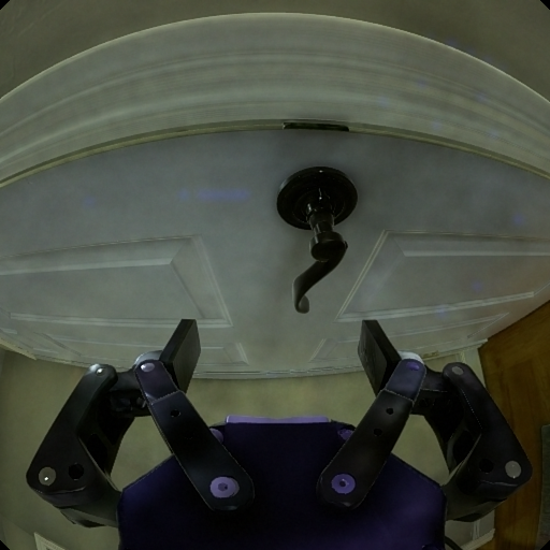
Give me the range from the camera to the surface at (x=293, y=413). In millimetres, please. 841 millimetres
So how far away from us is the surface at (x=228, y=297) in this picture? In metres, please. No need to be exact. 0.34 metres
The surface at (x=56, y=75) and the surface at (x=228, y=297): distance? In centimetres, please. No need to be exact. 31 centimetres
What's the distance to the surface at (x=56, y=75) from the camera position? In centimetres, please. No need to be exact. 7 centimetres
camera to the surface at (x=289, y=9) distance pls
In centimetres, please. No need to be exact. 8 centimetres
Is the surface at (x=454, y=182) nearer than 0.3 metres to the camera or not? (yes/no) yes
